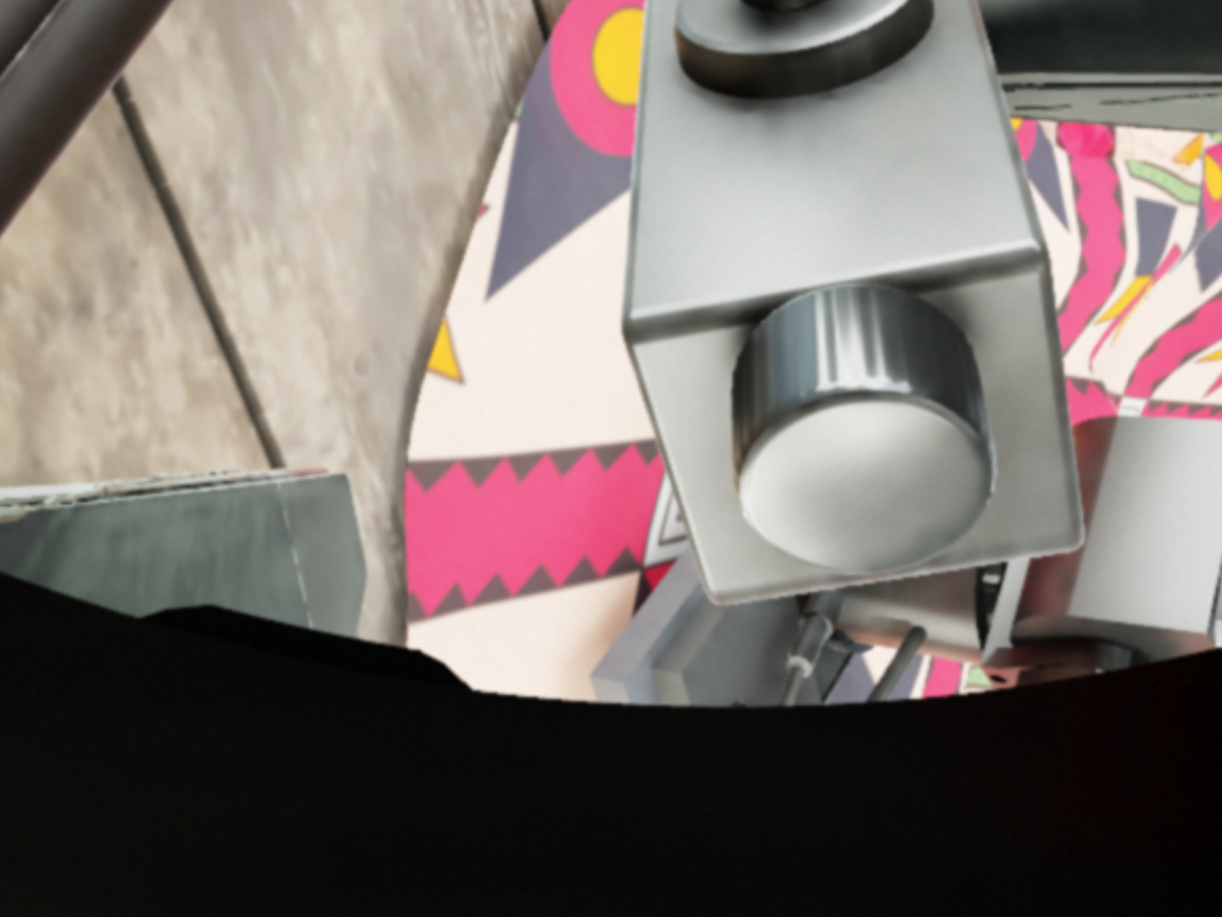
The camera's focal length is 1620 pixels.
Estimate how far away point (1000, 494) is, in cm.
12.3
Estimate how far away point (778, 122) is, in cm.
13.1
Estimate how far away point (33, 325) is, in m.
0.325
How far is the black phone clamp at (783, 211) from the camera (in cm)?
12.0
